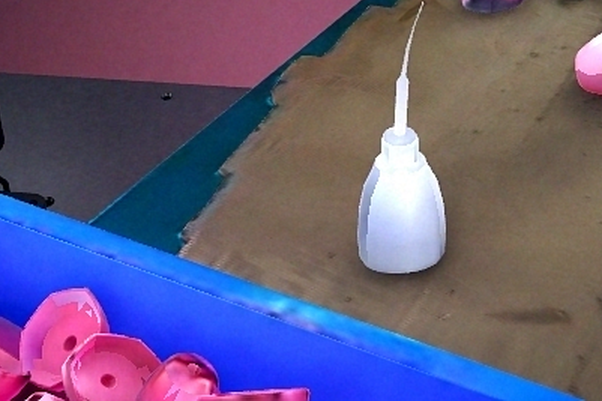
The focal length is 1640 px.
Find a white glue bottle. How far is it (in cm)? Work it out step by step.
Pixel: (391, 188)
Edges: (360, 199), (442, 199)
Apparent span = 442 - 360 = 82 px
True span: about 3.3 cm
Depth = focal length * true span / apparent span = 1640 * 3.3 / 82 = 66.0 cm
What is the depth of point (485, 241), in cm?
70.1
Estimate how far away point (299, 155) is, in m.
0.76
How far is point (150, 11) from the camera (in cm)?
221.3
